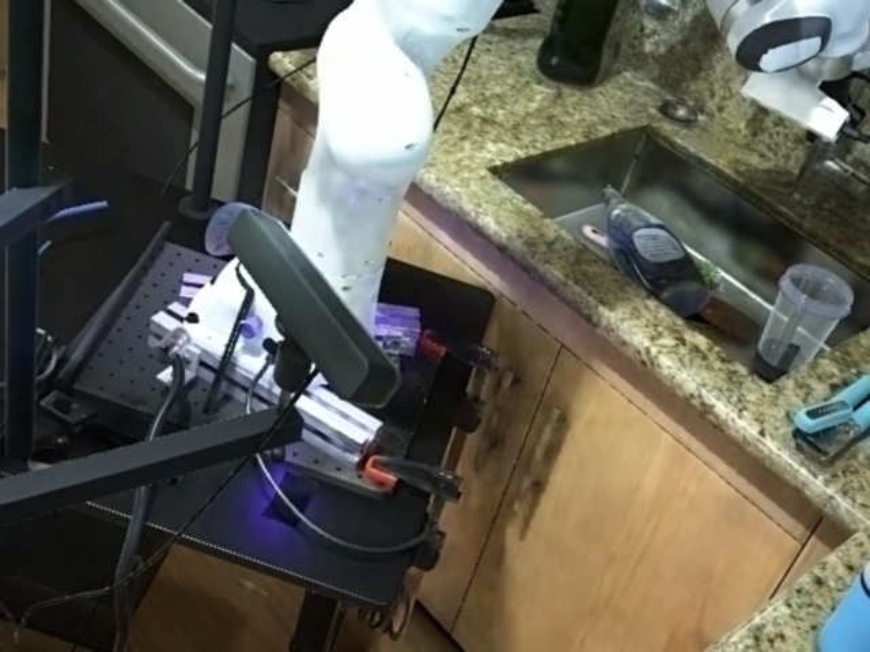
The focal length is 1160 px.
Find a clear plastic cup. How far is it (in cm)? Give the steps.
Location: (798, 299)
Edge pixels: (755, 368), (833, 273)
Apparent span = √((833 - 755)² + (368 - 273)²) = 123 px
Physical span ≈ 17.5 cm
Distance = focal length · physical span / apparent span = 1160 · 17.5 / 123 = 165.0 cm
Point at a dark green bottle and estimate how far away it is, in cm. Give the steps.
Location: (572, 41)
Edge pixels: (548, 29), (604, 46)
Apparent span = √((604 - 548)² + (46 - 29)²) = 59 px
Physical span ≈ 9.7 cm
Distance = focal length · physical span / apparent span = 1160 · 9.7 / 59 = 190.7 cm
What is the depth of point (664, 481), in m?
1.50
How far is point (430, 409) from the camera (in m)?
1.42
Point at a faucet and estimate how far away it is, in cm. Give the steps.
Location: (827, 154)
Edge pixels: (806, 205), (842, 140)
Apparent span = √((842 - 806)² + (205 - 140)²) = 74 px
Physical span ≈ 11.2 cm
Distance = focal length · physical span / apparent span = 1160 · 11.2 / 74 = 175.6 cm
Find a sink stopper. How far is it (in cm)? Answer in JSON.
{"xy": [674, 110], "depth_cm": 195.5}
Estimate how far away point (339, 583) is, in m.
1.18
